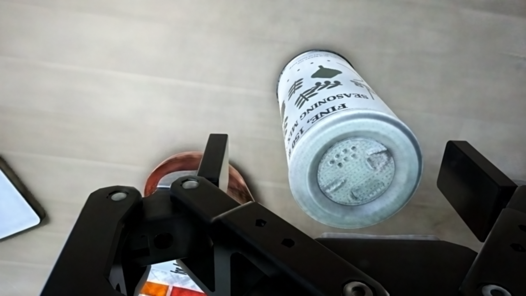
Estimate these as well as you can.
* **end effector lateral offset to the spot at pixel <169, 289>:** Left 9.3 centimetres
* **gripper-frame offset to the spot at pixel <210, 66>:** Left 6.0 centimetres, up 1.4 centimetres, forward 8.4 centimetres
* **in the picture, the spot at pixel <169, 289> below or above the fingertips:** Below
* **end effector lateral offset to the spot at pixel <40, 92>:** Left 16.7 centimetres
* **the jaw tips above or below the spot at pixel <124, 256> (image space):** Above
